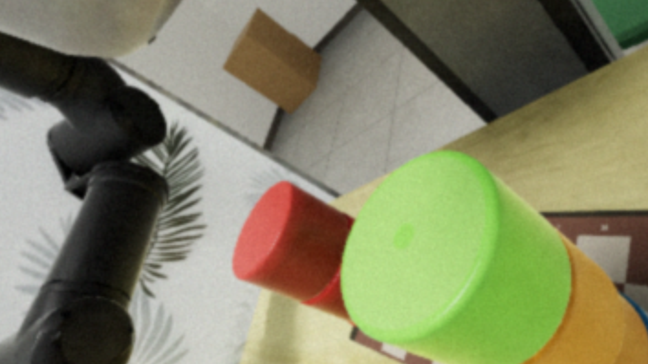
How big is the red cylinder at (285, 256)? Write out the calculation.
Real size ~ 5.0 cm
Opposite edges: (268, 290), (315, 197)
Apparent size = sqrt((315 - 268)**2 + (290 - 197)**2) = 104 px
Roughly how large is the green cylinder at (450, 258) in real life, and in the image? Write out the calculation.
Real size ~ 6.2 cm
Opposite edges: (355, 220), (567, 305)
Apparent size = sqrt((567 - 355)**2 + (305 - 220)**2) = 228 px
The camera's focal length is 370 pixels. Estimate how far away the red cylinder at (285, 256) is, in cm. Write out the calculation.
Distance = focal length * real size / apparent size = 370 * 5.0 / 104 = 17.8 cm
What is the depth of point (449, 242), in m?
0.087
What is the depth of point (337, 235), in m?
0.185
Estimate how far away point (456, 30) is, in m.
0.376
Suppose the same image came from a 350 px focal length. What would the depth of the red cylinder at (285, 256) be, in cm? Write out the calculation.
Distance = focal length * real size / apparent size = 350 * 5.0 / 104 = 16.8 cm
